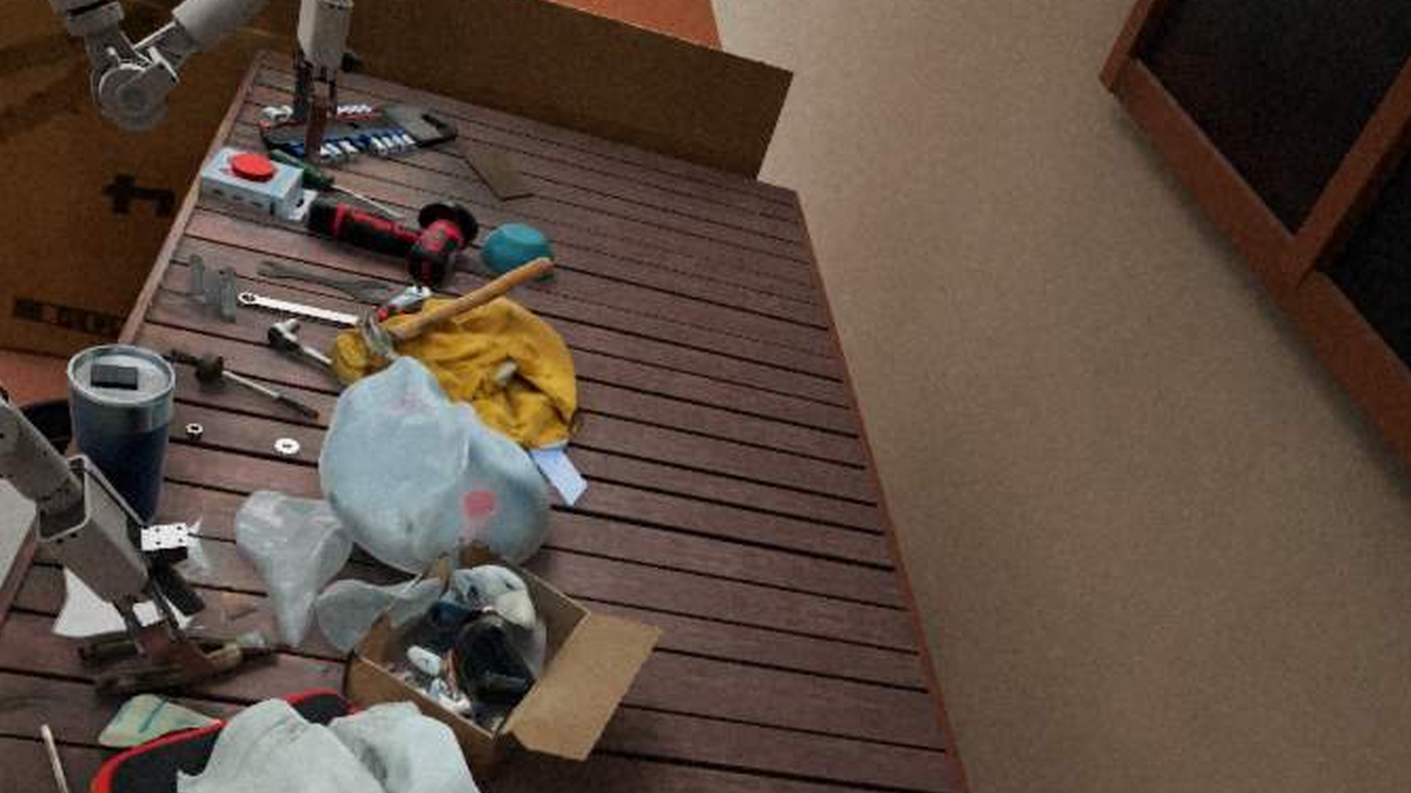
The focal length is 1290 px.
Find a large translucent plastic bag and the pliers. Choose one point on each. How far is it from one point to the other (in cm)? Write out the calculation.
Large translucent plastic bag: pixel (399, 460), depth ≈ 125.3 cm
Pliers: pixel (254, 650), depth ≈ 118.1 cm
Gap across the image ≈ 21.3 cm
Depth gap = 125.3 − 118.1 = 7.2 cm
Distance = √(gap across the image² + depth gap²) = √(21.3² + 7.2²) = 22.5 cm
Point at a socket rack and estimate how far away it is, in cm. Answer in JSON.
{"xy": [376, 123], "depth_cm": 202.7}
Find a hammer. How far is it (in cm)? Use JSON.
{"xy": [488, 294], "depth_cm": 159.5}
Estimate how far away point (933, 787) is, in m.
1.350
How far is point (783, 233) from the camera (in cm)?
224.5
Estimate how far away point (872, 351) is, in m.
2.897
